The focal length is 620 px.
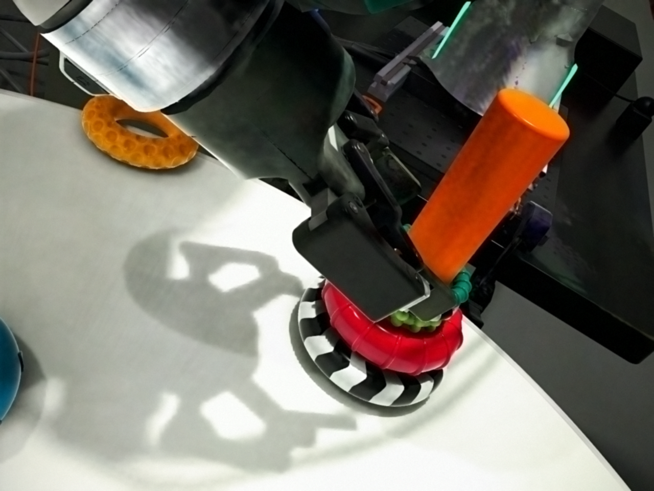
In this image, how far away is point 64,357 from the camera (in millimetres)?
322

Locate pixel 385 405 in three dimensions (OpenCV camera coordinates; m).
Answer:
(0.035, 0.096, 0.374)

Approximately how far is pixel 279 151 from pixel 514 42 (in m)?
0.497

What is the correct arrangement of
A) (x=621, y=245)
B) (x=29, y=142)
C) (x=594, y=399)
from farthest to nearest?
(x=594, y=399) → (x=621, y=245) → (x=29, y=142)

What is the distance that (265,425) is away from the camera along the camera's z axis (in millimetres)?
341

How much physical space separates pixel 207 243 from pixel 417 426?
0.185 m

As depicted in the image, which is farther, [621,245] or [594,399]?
[594,399]

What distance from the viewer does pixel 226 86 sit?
232 millimetres

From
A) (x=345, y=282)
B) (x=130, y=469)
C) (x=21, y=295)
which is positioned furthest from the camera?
(x=21, y=295)

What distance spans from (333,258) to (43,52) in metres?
2.031

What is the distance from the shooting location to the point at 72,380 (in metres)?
0.314

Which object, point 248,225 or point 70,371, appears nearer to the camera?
point 70,371

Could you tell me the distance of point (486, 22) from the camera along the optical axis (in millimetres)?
680

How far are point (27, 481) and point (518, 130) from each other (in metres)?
0.271

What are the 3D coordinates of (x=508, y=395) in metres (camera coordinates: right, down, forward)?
(0.129, 0.106, 0.439)

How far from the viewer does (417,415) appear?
390 mm

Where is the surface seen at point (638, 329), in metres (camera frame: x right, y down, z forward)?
(0.311, 0.084, 0.618)

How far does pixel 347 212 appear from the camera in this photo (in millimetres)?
240

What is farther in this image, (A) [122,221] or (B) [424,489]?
(A) [122,221]

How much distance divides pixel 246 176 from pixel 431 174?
0.424 m

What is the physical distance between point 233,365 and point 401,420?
110 millimetres

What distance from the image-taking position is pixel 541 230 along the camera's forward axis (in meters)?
0.584

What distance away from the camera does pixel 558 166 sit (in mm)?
812
